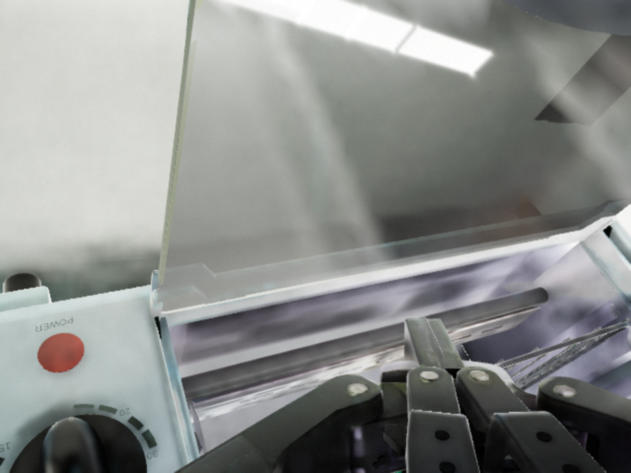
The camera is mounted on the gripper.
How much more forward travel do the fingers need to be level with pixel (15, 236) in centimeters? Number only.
1.5
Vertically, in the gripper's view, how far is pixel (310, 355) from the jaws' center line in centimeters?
down 4.0
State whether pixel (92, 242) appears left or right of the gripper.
left
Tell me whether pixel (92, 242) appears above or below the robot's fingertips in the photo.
above
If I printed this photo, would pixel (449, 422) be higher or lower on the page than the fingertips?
lower
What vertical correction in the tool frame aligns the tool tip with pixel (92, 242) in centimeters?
up 2.7
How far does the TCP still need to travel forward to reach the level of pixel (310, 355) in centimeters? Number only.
7.0
